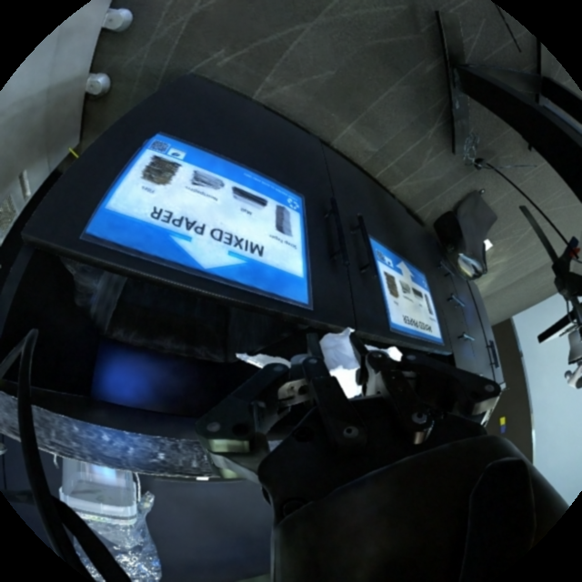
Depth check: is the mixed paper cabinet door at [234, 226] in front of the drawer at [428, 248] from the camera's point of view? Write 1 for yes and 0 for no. 1
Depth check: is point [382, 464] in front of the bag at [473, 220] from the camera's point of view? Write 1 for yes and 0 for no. 1
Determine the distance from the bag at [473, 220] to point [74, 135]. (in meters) About 1.740 meters.
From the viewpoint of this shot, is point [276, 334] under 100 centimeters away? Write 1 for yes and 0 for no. 1
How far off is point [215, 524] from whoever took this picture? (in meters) About 0.525 meters.
